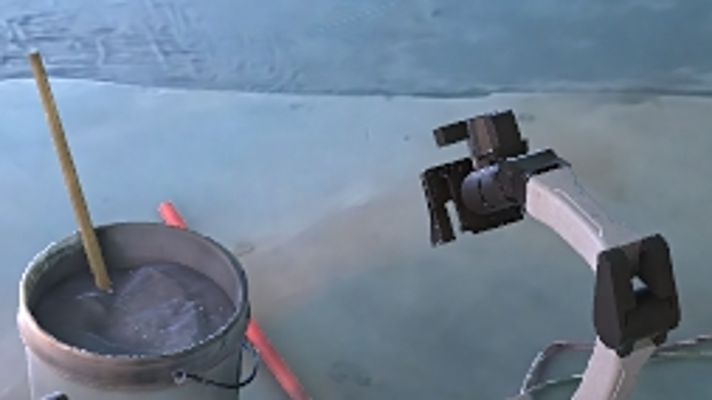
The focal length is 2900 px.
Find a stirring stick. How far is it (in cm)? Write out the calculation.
Position in the image: (85, 238)
Endpoints: (34, 53), (104, 290)
Apparent span = √((104 - 34)² + (290 - 53)²) = 247 px
True span ≈ 32.0 cm
Depth = focal length · true span / apparent span = 2900 · 32.0 / 247 = 375.7 cm
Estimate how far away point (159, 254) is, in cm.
382.4
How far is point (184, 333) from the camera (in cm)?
368.9
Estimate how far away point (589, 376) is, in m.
3.678
